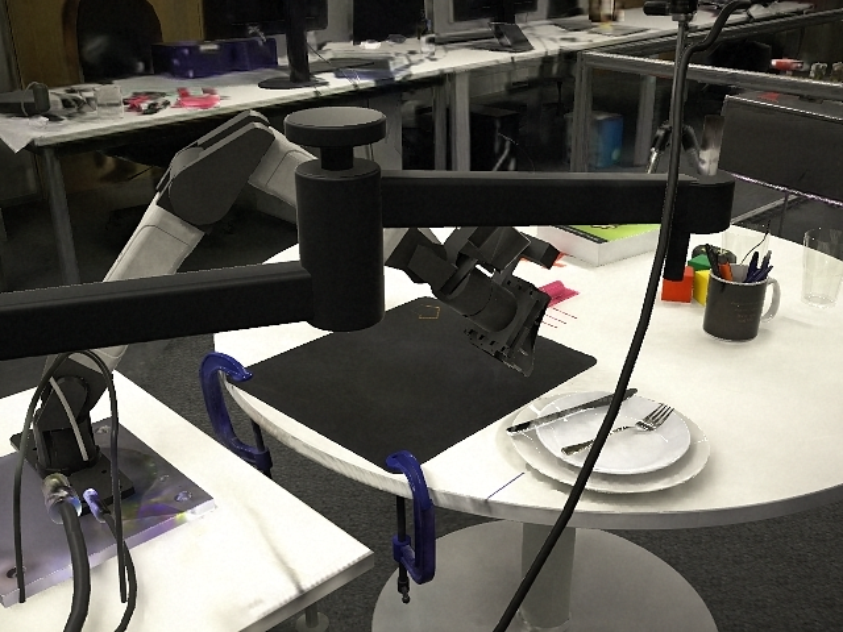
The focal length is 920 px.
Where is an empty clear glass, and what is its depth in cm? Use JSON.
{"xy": [821, 286], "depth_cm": 155.6}
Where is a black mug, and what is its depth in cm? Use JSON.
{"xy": [733, 321], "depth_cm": 143.5}
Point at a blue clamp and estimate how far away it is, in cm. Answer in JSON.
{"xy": [210, 390], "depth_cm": 139.5}
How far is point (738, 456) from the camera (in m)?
1.154
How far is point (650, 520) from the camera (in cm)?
105.2
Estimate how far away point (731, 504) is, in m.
1.061
